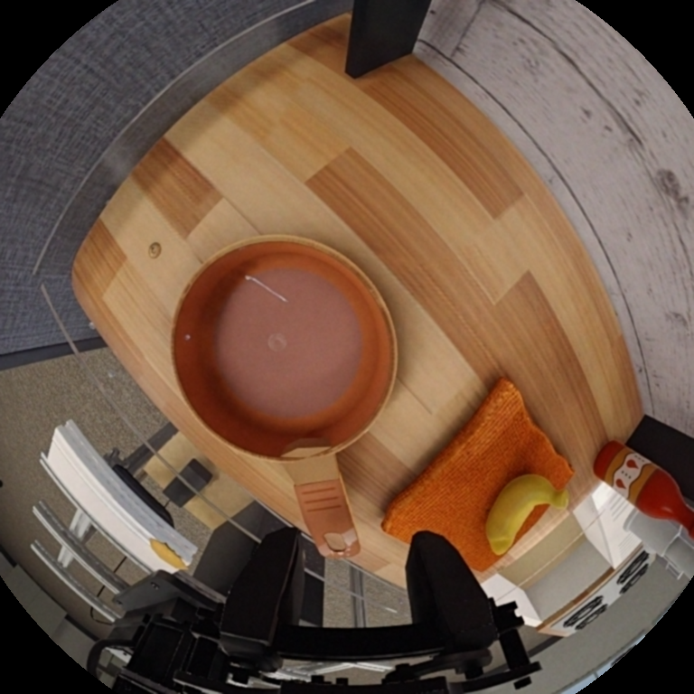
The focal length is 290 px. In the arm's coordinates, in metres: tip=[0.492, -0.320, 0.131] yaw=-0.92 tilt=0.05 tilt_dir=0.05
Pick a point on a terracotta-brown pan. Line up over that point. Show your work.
Terracotta-brown pan: at (300, 332)
Going straight down, the gripper lands at: (349, 475)
Offset right in the image ≈ -0.022 m
Offset up in the image ≈ 0.076 m
Image right, in the arm's axes = (cos(yaw), sin(yaw)) = (cos(-0.92), sin(-0.92)) = (0.606, -0.796)
Image up, in the arm's axes = (-sin(yaw), cos(yaw)) = (0.796, 0.606)
Move = offset right × image right + offset up × image up = -0.022 × (0.606, -0.796) + 0.076 × (0.796, 0.606) = (0.047, 0.064) m
New position = tip + move = (0.492, -0.320) + (0.047, 0.064) = (0.539, -0.256) m
Distance to move = √(0.047² + 0.064²) = 0.079 m
Lined up before the move (within 0.02 m)? 0.079 ≥ 0.02, so no
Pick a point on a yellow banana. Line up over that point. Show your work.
Yellow banana: at (506, 511)
Going straight down, the gripper lands at: (349, 475)
Offset right in the image ≈ 0.085 m
Offset up in the image ≈ -0.020 m
Image right, in the arm's axes = (cos(yaw), sin(yaw)) = (cos(-0.92), sin(-0.92)) = (0.606, -0.796)
Image up, in the arm's axes = (-sin(yaw), cos(yaw)) = (0.796, 0.606)
Move = offset right × image right + offset up × image up = 0.085 × (0.606, -0.796) + (-0.020) × (0.796, 0.606) = (0.036, -0.080) m
New position = tip + move = (0.492, -0.320) + (0.036, -0.080) = (0.528, -0.400) m
Distance to move = √(0.036² + (-0.080)²) = 0.088 m
Lined up before the move (within 0.02 m)? 0.088 ≥ 0.02, so no
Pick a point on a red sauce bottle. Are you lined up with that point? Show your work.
Red sauce bottle: at (623, 472)
Going straight down, the gripper lands at: (349, 475)
Offset right in the image ≈ 0.188 m
Offset up in the image ≈ -0.015 m
Image right, in the arm's axes = (cos(yaw), sin(yaw)) = (cos(-0.92), sin(-0.92)) = (0.606, -0.796)
Image up, in the arm's axes = (-sin(yaw), cos(yaw)) = (0.796, 0.606)
Move = offset right × image right + offset up × image up = 0.188 × (0.606, -0.796) + (-0.015) × (0.796, 0.606) = (0.102, -0.159) m
New position = tip + move = (0.492, -0.320) + (0.102, -0.159) = (0.594, -0.479) m
Distance to move = √(0.102² + (-0.159)²) = 0.189 m
Lined up (within 0.02 m)? 0.189 ≥ 0.02, so no
